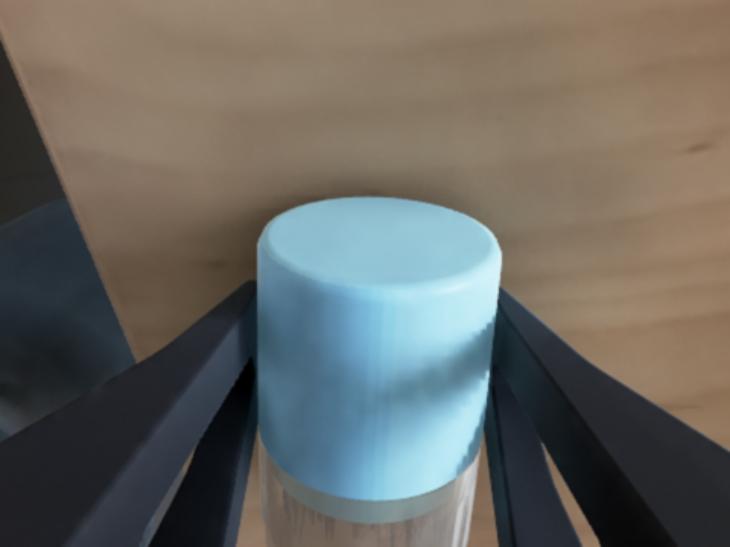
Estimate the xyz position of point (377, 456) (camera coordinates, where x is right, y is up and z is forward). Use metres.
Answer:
(0.002, -0.028, 0.094)

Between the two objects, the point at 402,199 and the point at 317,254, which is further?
the point at 402,199

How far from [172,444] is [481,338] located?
0.160ft

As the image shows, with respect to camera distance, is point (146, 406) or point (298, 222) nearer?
point (146, 406)

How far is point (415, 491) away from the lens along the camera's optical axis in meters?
0.099

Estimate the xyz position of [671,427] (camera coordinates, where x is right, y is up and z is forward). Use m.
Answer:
(0.033, -0.017, 0.065)

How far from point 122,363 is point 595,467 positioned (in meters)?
0.358

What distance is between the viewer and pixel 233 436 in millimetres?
101

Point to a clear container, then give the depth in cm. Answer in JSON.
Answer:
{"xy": [397, 404], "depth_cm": 9.1}

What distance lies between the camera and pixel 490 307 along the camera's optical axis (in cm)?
9.5

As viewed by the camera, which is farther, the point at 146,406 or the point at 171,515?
the point at 171,515

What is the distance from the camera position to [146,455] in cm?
6.1

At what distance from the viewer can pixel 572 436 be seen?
6.9 centimetres

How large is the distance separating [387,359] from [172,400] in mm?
31

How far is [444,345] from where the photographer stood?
8.9cm

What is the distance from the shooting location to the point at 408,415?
0.092 meters

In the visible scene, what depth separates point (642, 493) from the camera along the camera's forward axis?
0.055 m
